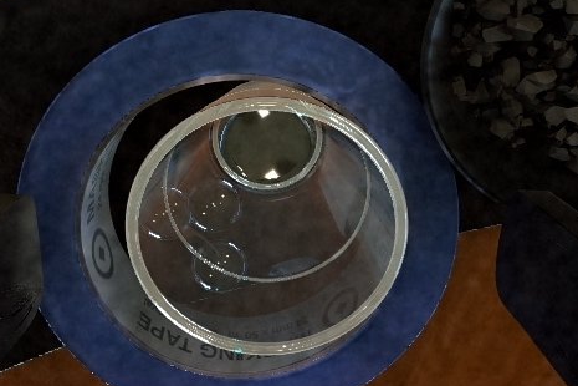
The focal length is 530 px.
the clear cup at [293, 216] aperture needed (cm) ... 5.1
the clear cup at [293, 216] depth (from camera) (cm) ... 13.8
